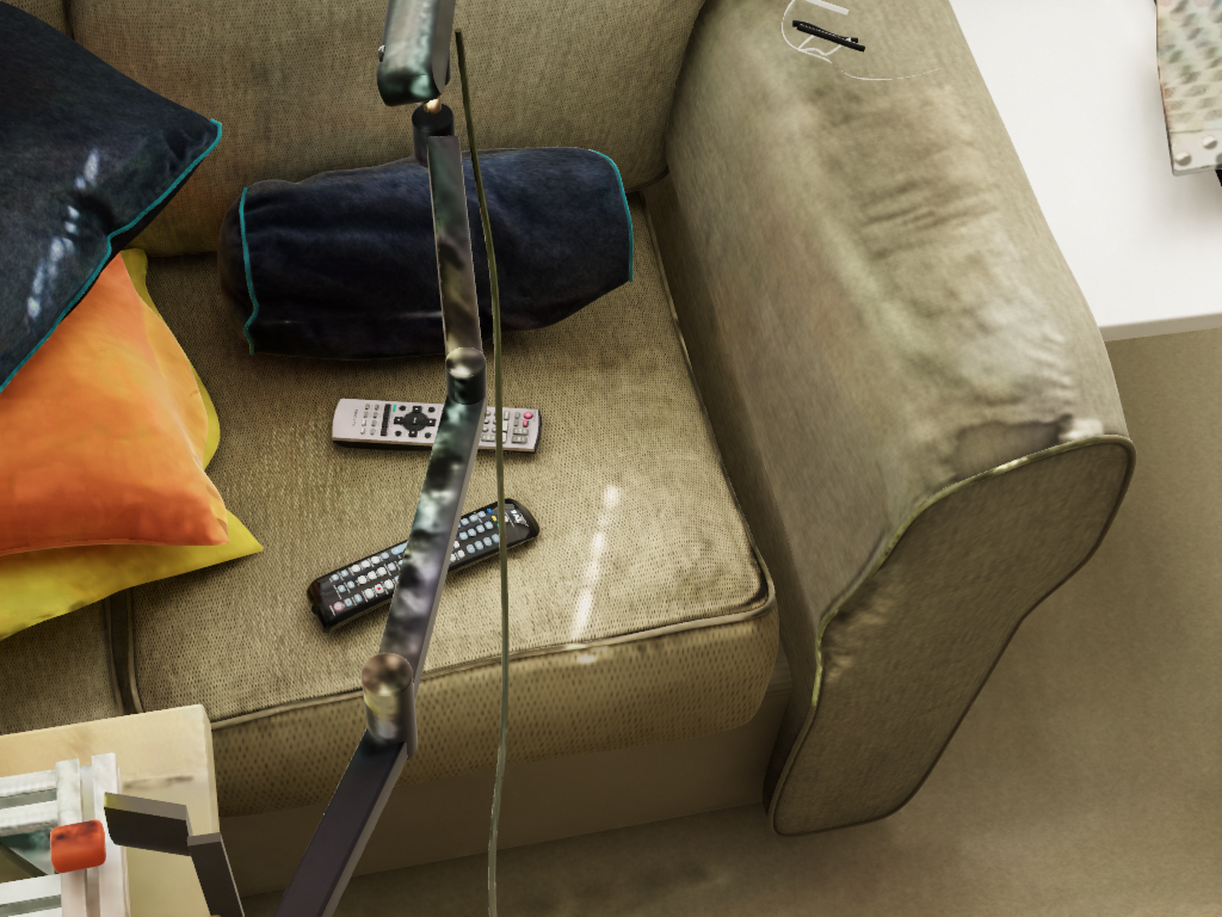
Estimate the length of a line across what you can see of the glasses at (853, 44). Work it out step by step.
Physical size ≈ 15.1 cm
Edge pixels: (782, 19), (930, 71)
Size in the image = √((930 - 782)² + (71 - 19)²) = 157 px
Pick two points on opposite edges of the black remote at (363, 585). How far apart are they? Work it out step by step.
Physical size ≈ 4.7 cm
Edge pixels: (352, 562), (375, 608)
Size in the image = √((375 - 352)² + (608 - 562)²) = 51 px
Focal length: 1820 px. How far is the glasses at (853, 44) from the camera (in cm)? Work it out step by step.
Distance = focal length · physical size / size in the image = 1820 · 15.1 / 157 = 175.0 cm
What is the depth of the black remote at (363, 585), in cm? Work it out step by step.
Distance = focal length · physical size / size in the image = 1820 · 4.7 / 51 = 167.7 cm
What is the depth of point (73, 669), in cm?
159.2
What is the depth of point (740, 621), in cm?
162.2
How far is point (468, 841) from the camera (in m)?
1.911
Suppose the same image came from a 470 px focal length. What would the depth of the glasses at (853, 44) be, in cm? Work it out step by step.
Distance = focal length · physical size / size in the image = 470 · 15.1 / 157 = 45.2 cm
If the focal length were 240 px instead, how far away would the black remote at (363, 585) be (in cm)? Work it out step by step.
Distance = focal length · physical size / size in the image = 240 · 4.7 / 51 = 22.1 cm
